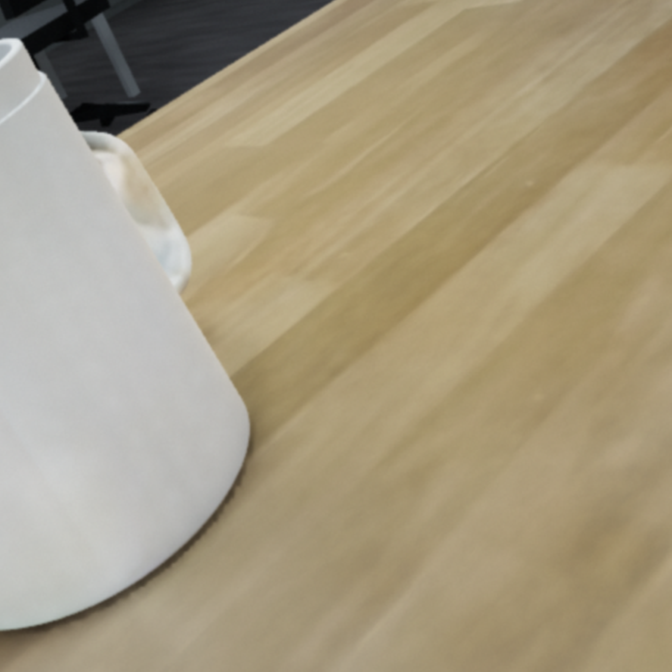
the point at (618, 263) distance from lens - 8 in.
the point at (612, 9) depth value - 13 in.
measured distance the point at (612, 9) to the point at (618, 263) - 6 in.
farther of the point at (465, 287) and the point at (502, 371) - The point at (465, 287).
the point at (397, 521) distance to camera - 6 in.
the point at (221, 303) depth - 10 in.
